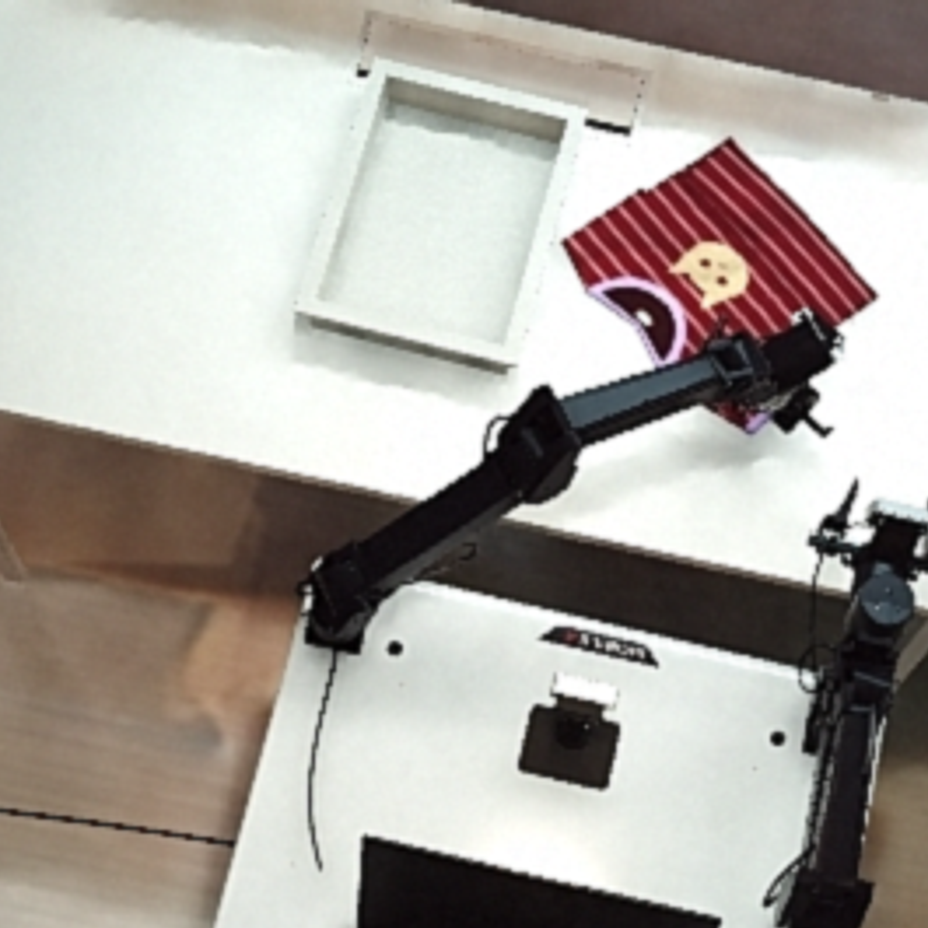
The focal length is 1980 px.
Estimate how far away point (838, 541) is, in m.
2.26
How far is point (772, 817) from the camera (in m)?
2.33
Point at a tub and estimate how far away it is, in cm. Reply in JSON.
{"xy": [432, 264], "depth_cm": 252.4}
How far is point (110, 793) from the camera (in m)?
3.07
